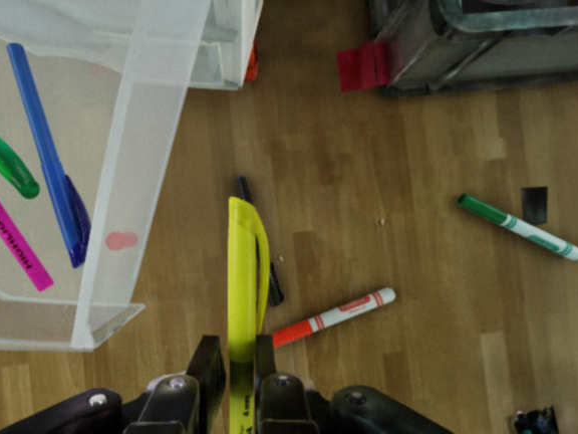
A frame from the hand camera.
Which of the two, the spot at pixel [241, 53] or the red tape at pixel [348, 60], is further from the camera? red tape at pixel [348, 60]
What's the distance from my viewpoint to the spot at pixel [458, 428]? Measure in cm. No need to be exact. 37
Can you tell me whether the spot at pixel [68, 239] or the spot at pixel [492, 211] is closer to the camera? spot at pixel [68, 239]
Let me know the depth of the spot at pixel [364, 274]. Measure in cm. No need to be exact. 36
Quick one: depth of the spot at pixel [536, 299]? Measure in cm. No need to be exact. 39
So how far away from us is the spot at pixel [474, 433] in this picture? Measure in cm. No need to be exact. 37
